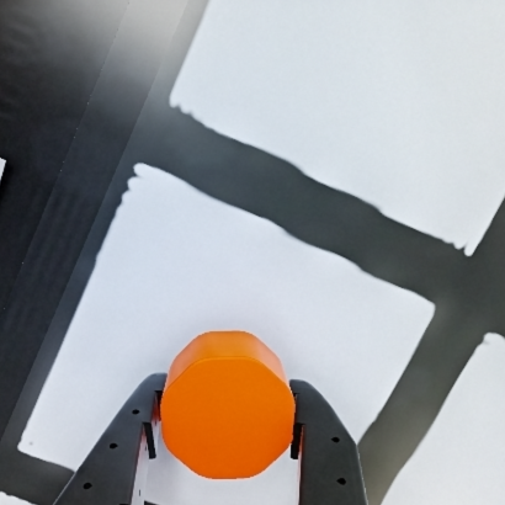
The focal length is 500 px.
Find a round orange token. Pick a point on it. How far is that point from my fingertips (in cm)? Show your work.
Where the fingertips would meet: at (221, 378), depth ≈ 12.9 cm
Round orange token: at (210, 413), depth ≈ 11.2 cm
Forward = object depth − fingertip depth = 11.2 − 12.9 = -1.7 cm
Right of the fingertips ≈ -0.3 cm
Down from the fingertips ≈ 0.5 cm
Distance = √(forward² + right² + down²) = √((-1.7)² + (-0.3)² + 0.5²) = 1.8 cm
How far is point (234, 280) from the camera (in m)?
0.127
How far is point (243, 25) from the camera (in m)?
0.114
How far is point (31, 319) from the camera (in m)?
0.130
